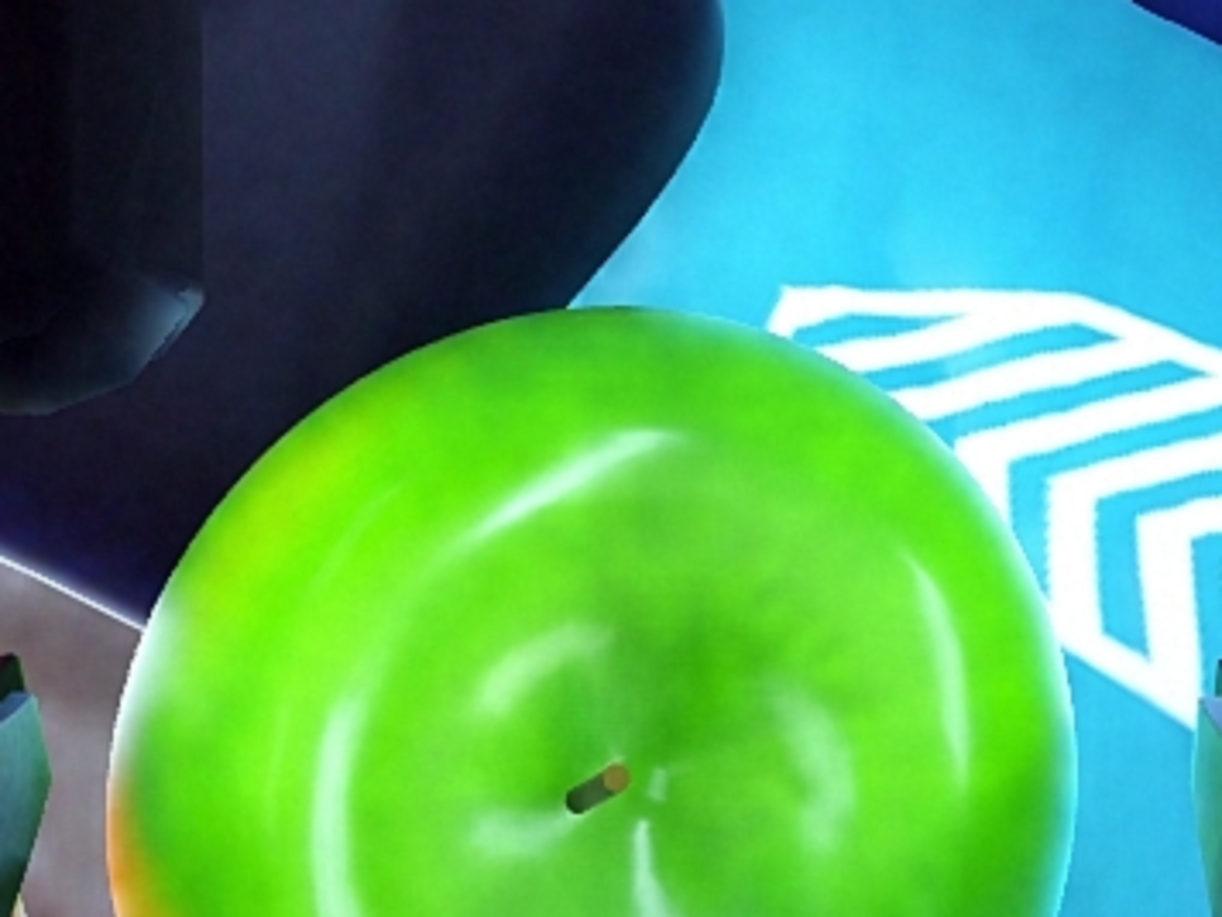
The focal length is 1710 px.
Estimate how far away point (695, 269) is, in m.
0.19
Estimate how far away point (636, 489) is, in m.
0.12
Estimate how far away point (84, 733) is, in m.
0.21
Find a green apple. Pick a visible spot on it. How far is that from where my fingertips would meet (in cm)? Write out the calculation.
Where the fingertips would meet: at (625, 681), depth ≈ 13.4 cm
Green apple: at (722, 716), depth ≈ 12.5 cm
Forward = object depth - fingertip depth = 12.5 - 13.4 = -0.9 cm
Right of the fingertips ≈ 0.8 cm
Down from the fingertips ≈ 0.2 cm
Total distance = √(forward² + right² + down²) = √((-0.9)² + 0.8² + 0.2²) = 1.2 cm
